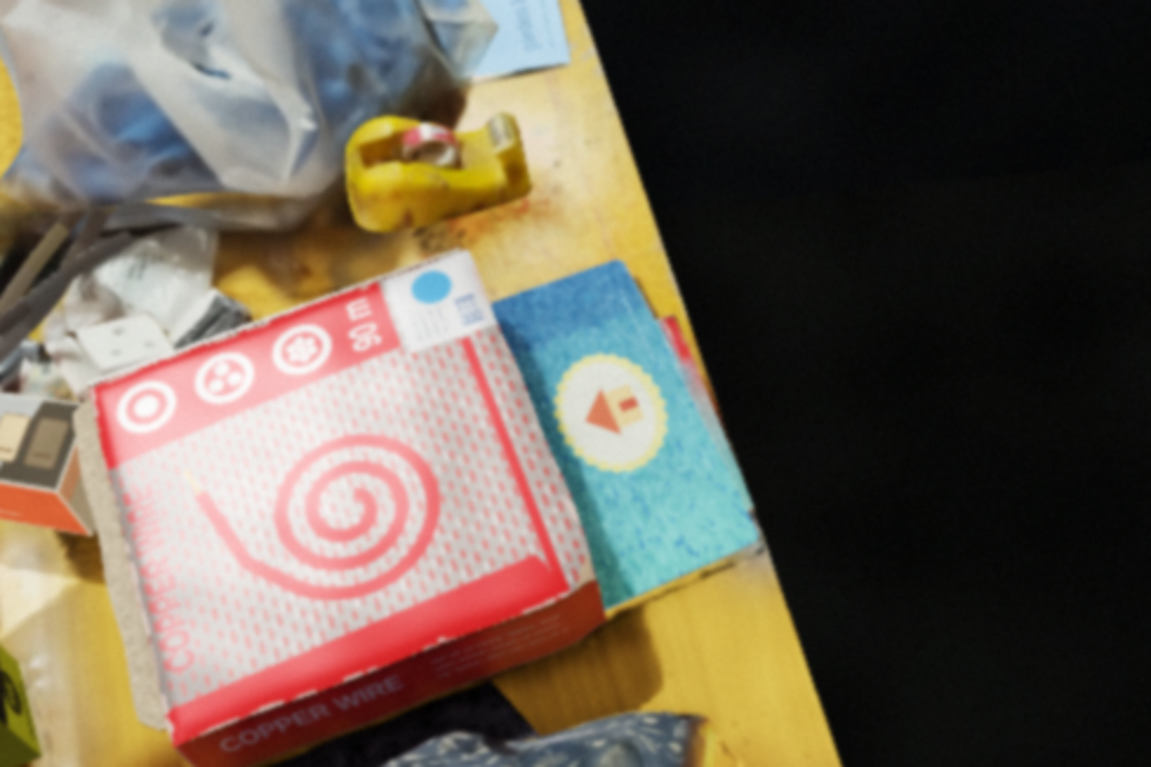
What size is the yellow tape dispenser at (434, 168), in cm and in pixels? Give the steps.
Actual size ≈ 10.5 cm
Endpoints: (346, 179), (524, 157)
Apparent size = √((524 - 346)² + (179 - 157)²) = 179 px
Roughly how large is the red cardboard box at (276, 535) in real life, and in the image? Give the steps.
Actual size ≈ 23.3 cm
Endpoints: (108, 597), (545, 438)
Apparent size = √((545 - 108)² + (597 - 438)²) = 465 px
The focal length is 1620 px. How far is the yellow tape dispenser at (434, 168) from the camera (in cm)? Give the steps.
Distance from the camera = focal length · actual size / apparent size = 1620 · 10.5 / 179 = 95.0 cm
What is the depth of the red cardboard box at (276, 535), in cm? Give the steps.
Distance from the camera = focal length · actual size / apparent size = 1620 · 23.3 / 465 = 81.2 cm
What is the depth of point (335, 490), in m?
0.820
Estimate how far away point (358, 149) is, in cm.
94.9
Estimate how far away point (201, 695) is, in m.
0.776
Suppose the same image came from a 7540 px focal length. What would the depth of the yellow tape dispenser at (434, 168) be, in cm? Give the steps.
Distance from the camera = focal length · actual size / apparent size = 7540 · 10.5 / 179 = 442.3 cm
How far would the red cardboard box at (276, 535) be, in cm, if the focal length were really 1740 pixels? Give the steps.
Distance from the camera = focal length · actual size / apparent size = 1740 · 23.3 / 465 = 87.2 cm
